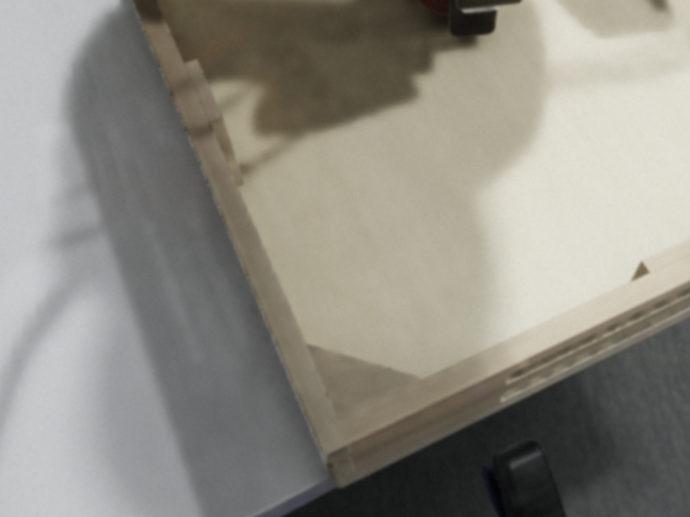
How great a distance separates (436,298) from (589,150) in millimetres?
100

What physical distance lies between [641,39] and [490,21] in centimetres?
7.8

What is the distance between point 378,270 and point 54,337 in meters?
0.127

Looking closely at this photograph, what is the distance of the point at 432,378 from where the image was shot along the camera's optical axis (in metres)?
0.264

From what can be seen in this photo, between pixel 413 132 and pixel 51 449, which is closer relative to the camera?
pixel 51 449

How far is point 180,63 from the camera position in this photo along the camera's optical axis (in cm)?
32.8

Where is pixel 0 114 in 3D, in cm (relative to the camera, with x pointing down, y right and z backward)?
(-6.5, -15.2, -39.0)

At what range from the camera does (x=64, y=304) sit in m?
0.345

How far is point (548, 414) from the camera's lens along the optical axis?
105.2 cm

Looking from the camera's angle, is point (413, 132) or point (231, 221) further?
point (413, 132)

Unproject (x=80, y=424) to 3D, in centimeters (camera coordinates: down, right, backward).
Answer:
(6.0, -9.5, -32.3)

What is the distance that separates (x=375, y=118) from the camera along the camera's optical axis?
371 mm

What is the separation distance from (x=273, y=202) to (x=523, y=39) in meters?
0.145

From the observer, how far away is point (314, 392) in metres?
0.265

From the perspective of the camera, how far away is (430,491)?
1.024 m

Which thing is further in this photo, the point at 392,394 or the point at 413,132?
the point at 413,132

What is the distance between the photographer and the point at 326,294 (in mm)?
334

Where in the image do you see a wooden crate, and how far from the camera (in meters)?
(644,179), 0.347 meters
